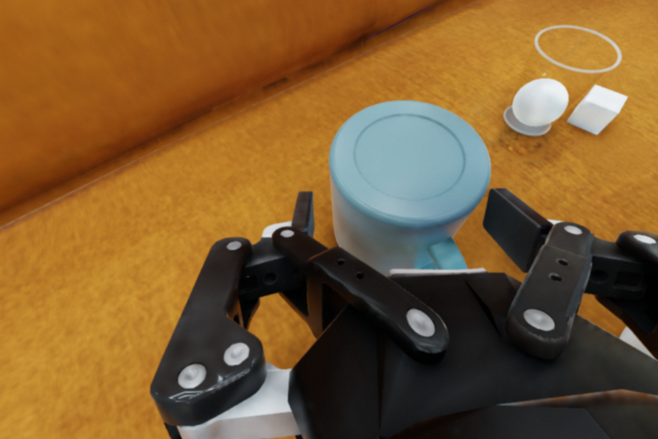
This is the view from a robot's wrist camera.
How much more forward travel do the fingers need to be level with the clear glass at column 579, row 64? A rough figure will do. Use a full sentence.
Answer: Only counting the approach direction, the clear glass at column 579, row 64 is forward of the fingertip plane by 12 cm.
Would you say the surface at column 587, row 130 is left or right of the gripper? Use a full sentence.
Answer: To reach the surface at column 587, row 130, the hand has to go right.
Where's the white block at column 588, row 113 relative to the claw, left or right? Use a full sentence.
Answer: To grasp the white block at column 588, row 113, the jaws have to slide right.
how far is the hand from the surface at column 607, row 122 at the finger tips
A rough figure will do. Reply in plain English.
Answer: Distance from the fingertips to the surface at column 607, row 122: 22 cm.
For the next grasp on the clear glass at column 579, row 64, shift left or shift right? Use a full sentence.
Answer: Compared with the jaws, the clear glass at column 579, row 64 is off to the right.
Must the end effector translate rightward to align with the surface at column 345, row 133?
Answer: no
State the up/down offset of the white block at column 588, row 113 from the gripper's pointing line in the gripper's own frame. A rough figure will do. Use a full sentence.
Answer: To line the gripper up with the white block at column 588, row 113 in its own frame, it must move 2 cm up.
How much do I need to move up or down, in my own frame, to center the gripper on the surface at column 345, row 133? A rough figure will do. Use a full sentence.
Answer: In the wrist camera image, the vertical offset of the surface at column 345, row 133 from the gripper's pointing line is 3 cm up.
